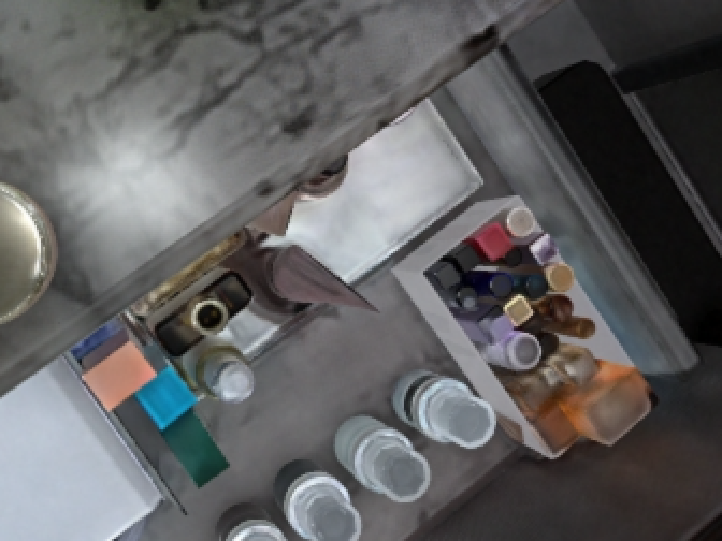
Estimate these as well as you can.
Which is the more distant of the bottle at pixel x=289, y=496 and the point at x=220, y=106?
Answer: bottle at pixel x=289, y=496
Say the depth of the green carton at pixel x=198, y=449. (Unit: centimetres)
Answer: 52.1
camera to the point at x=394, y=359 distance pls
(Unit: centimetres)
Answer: 67.3
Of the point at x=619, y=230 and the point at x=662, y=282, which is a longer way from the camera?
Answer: point at x=662, y=282
